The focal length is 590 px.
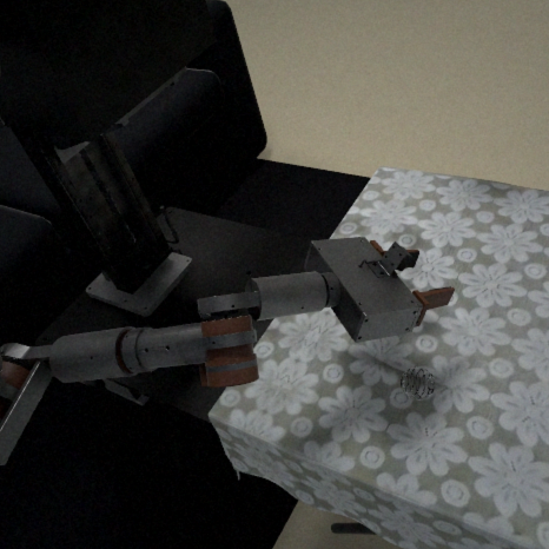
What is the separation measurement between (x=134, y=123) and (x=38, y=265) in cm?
51.2

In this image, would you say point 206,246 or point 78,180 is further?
point 206,246

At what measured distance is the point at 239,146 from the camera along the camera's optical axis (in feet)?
6.883

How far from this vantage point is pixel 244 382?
625 mm

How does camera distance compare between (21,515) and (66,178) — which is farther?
(21,515)

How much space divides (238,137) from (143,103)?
126.5 centimetres

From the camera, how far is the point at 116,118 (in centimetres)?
78.9

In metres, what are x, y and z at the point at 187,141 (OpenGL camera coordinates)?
(-0.273, 0.421, -1.878)

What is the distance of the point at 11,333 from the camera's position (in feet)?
4.959

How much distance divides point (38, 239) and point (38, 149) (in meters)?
0.516

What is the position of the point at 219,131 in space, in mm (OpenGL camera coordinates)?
(-183, 483, -1988)

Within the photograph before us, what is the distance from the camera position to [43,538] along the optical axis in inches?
54.03

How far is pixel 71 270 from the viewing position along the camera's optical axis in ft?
5.305

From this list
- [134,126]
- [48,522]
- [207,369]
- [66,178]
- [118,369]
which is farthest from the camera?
[134,126]

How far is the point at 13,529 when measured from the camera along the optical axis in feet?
4.618

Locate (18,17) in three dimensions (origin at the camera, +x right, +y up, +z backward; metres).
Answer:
(-0.281, 0.283, -0.661)

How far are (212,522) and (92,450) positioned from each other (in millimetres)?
395

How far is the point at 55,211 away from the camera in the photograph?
152.5 centimetres

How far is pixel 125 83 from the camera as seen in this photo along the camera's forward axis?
0.787 m

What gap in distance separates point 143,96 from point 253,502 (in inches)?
35.57

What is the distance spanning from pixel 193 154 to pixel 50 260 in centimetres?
60.7

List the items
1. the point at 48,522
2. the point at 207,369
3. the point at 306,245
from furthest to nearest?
the point at 48,522 > the point at 306,245 > the point at 207,369

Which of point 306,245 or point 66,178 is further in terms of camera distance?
point 306,245
